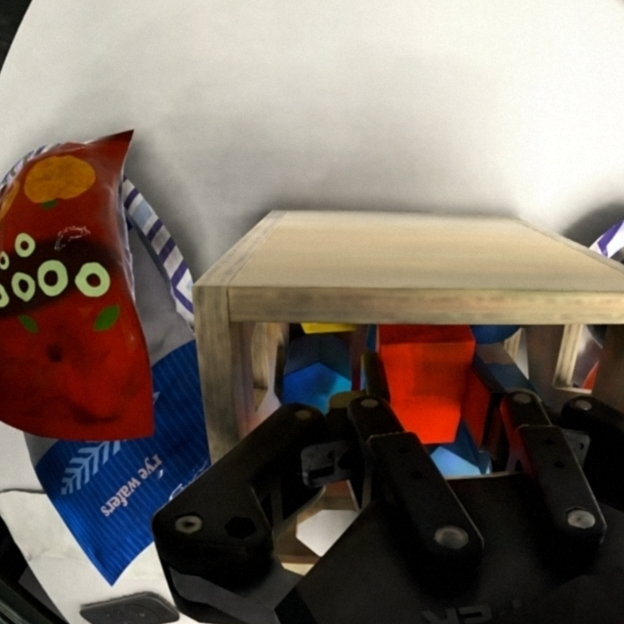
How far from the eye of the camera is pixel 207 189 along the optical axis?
0.242 m

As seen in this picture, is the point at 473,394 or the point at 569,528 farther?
the point at 473,394

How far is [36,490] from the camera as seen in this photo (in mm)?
336

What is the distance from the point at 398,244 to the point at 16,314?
0.170 meters

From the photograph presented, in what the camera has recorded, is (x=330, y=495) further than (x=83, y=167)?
Yes

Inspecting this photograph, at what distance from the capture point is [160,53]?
216mm

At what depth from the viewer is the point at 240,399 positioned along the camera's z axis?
128mm

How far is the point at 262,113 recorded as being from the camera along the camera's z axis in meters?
0.226

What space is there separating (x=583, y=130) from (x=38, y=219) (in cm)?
28.3

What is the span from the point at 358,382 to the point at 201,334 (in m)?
0.161

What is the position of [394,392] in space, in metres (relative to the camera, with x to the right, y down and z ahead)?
(0.029, 0.029, 0.159)

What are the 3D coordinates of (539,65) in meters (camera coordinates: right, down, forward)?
(0.126, -0.137, 0.205)

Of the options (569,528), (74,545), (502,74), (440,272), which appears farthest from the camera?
(74,545)

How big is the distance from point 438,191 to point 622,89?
5.37 inches

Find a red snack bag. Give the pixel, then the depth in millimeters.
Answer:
(53, 301), 170 millimeters

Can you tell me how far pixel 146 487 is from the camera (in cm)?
19.4

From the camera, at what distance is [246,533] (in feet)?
0.266

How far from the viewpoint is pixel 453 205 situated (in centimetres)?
23.7
